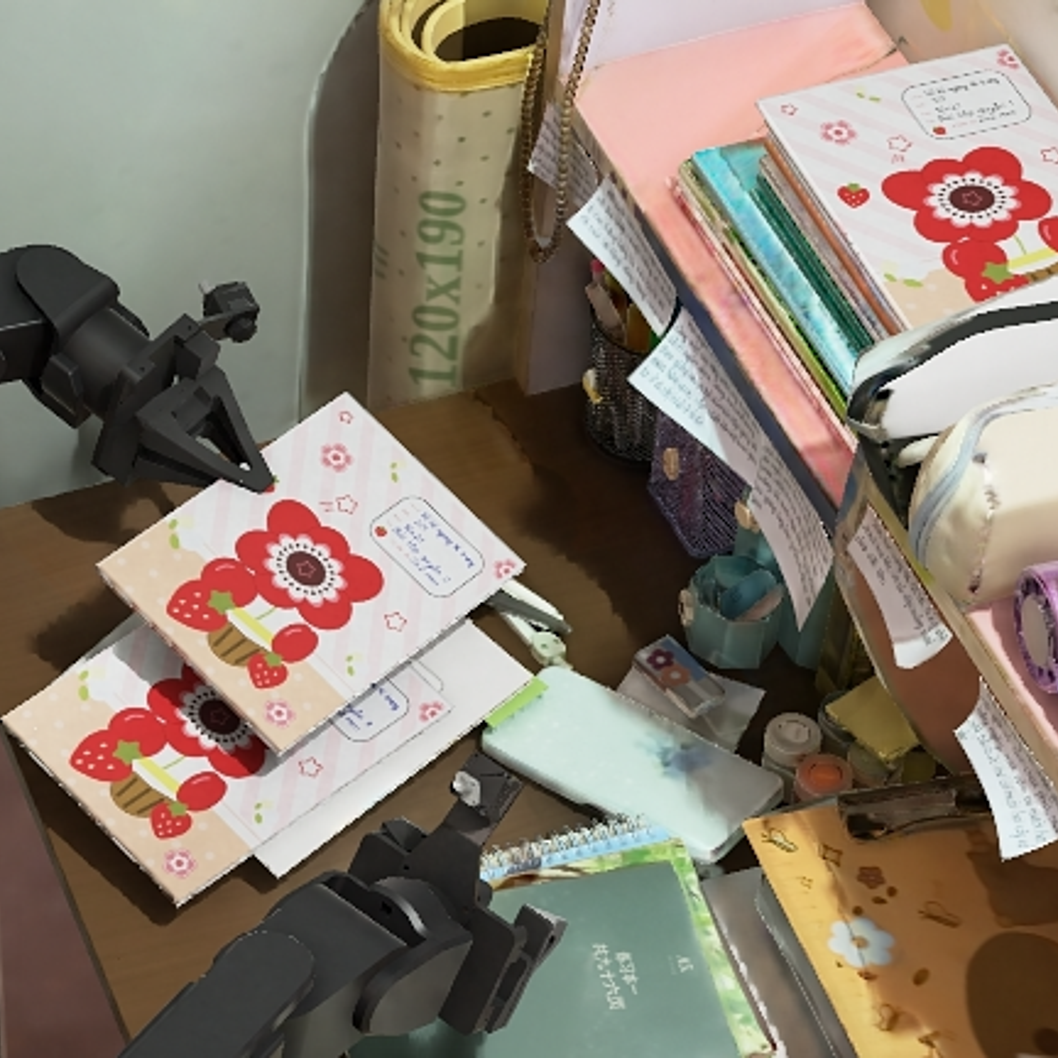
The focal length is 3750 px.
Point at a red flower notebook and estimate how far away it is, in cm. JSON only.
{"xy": [346, 520], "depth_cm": 224.4}
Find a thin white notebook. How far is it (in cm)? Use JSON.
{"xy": [454, 655], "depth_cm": 225.2}
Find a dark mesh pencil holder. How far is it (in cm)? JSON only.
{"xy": [596, 434], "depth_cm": 243.0}
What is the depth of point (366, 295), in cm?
256.9
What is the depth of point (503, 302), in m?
2.42
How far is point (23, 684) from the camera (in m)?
2.28
